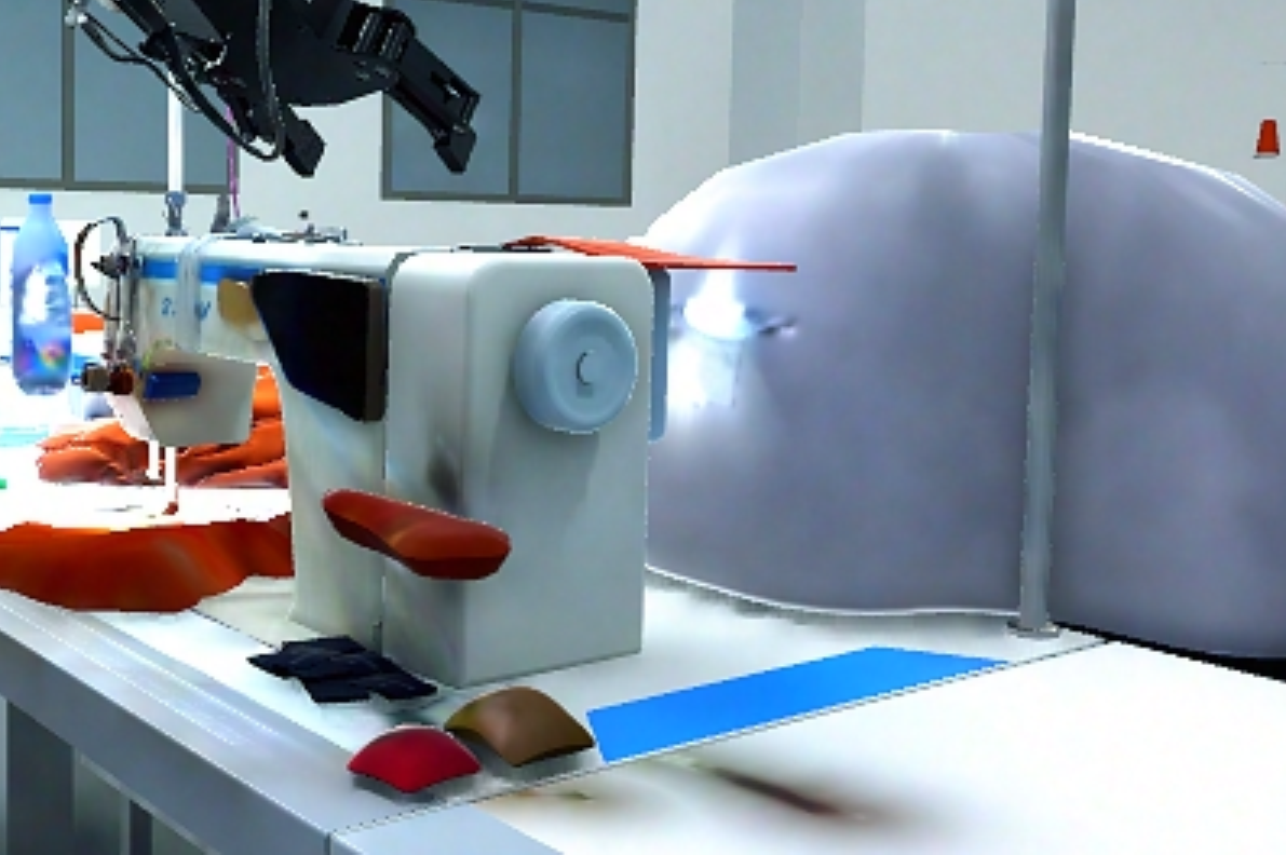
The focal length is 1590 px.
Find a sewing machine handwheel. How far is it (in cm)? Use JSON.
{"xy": [584, 390], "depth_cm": 81.5}
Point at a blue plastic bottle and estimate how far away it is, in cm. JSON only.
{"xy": [40, 293], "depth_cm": 203.5}
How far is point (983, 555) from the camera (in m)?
0.976
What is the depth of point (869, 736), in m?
0.752
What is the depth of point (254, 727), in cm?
74.8
